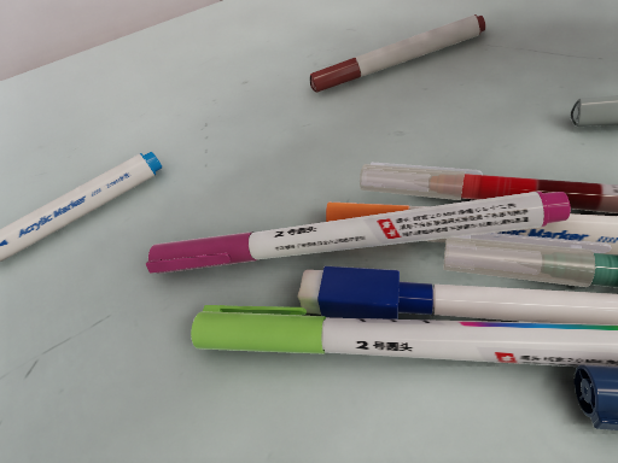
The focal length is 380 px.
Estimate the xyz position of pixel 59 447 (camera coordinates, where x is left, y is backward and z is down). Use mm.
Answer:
(71, -109, 62)

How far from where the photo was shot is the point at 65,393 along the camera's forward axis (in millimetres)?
121

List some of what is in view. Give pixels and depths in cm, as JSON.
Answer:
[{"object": "grey pen cap", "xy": [588, 115], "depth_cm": 16.1}, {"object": "white pen", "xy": [471, 25], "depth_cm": 24.7}, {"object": "light green pen cap", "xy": [240, 324], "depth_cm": 11.4}]

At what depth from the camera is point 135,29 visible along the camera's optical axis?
0.451 metres

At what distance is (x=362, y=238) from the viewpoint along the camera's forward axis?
12.4 centimetres

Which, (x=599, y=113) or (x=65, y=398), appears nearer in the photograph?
(x=65, y=398)

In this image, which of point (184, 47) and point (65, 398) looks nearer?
point (65, 398)

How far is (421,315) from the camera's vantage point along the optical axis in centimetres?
11.8

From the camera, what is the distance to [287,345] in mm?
110

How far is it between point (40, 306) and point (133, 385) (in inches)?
2.48

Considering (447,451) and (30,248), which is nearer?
(447,451)

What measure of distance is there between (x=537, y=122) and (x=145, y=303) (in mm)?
186

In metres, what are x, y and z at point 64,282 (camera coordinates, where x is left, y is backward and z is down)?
(0.101, -0.158, 0.021)

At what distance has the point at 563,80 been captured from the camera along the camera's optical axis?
0.197 meters

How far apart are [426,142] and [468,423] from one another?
125 millimetres

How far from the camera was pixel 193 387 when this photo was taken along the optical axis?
11.5cm

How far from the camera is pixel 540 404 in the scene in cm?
9.4

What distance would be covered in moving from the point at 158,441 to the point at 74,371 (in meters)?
0.044
